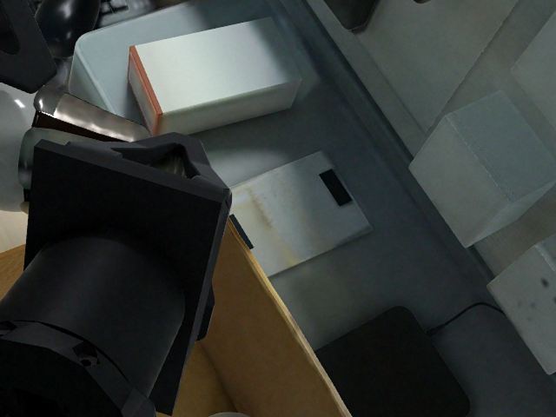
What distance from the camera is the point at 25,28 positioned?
32.6 cm

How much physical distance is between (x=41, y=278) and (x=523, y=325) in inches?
19.52

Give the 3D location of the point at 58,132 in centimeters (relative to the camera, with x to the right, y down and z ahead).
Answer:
(-9.2, -3.2, 34.9)

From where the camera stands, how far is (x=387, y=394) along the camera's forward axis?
71.3 centimetres

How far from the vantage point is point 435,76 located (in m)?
0.739

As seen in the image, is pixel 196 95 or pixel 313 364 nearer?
pixel 313 364

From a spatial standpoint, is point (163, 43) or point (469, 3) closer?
point (469, 3)

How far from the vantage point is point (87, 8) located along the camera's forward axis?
883 millimetres

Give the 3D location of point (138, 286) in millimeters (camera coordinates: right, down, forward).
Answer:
(-45, 25, 269)

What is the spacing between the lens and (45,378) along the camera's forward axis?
0.767 ft

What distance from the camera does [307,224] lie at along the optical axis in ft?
2.588

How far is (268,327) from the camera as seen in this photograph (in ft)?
1.955

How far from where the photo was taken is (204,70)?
78.4 cm

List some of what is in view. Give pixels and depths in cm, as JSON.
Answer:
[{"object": "small white product box", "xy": [260, 73], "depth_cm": 79.6}]

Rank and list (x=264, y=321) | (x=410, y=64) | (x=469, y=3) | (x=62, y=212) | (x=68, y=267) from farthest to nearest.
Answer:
(x=410, y=64)
(x=469, y=3)
(x=264, y=321)
(x=62, y=212)
(x=68, y=267)

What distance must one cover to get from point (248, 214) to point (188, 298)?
1.598 ft

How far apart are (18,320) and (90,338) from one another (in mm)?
22

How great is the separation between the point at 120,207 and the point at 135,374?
2.35 inches
